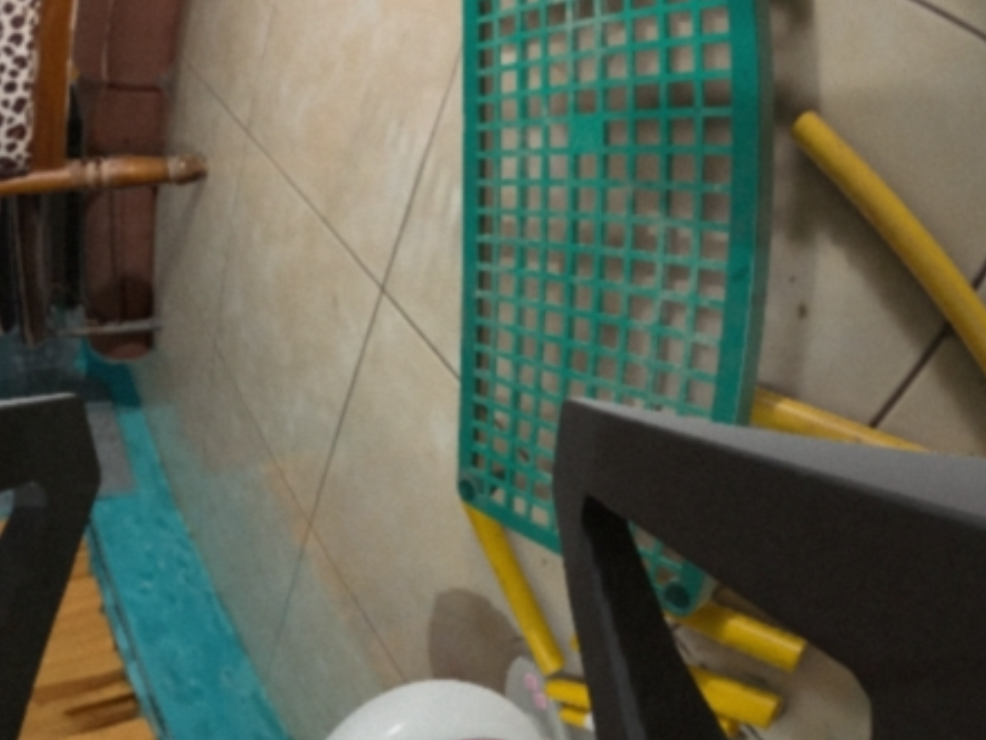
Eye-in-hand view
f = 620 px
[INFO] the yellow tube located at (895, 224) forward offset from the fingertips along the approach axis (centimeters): 16
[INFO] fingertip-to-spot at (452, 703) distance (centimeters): 45
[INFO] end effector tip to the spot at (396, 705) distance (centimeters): 44
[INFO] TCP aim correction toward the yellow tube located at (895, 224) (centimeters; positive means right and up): [+24, +1]
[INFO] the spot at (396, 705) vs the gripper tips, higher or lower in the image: lower
